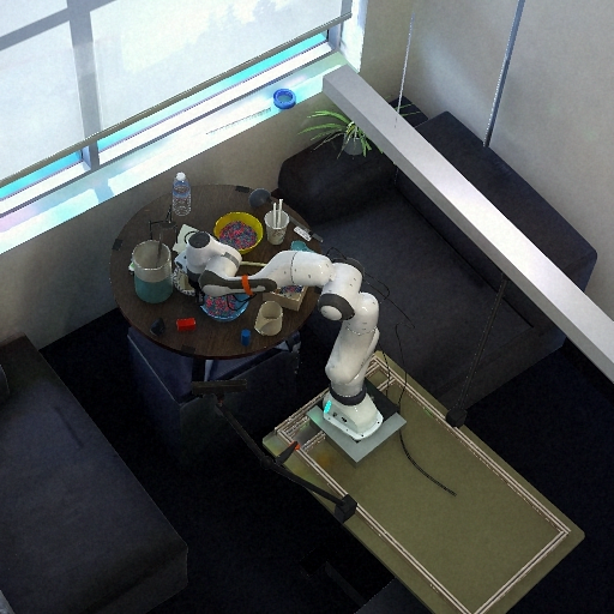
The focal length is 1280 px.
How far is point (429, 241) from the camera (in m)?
5.52
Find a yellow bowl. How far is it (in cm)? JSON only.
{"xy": [246, 217], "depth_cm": 467.0}
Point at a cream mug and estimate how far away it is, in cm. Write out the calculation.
Location: (271, 323)
Endpoints: (265, 334), (274, 302)
Apparent span = √((274 - 265)² + (334 - 302)²) = 33 px
True span ≈ 11.5 cm
Depth = focal length · true span / apparent span = 1280 · 11.5 / 33 = 446.1 cm
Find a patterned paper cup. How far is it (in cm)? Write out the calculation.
Location: (272, 235)
Endpoints: (277, 210), (277, 244)
Apparent span = 244 - 210 = 34 px
True span ≈ 12.5 cm
Depth = focal length · true span / apparent span = 1280 · 12.5 / 34 = 470.6 cm
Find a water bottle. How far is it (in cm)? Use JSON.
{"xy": [184, 199], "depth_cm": 464.5}
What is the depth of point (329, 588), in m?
5.02
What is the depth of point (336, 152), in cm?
555.1
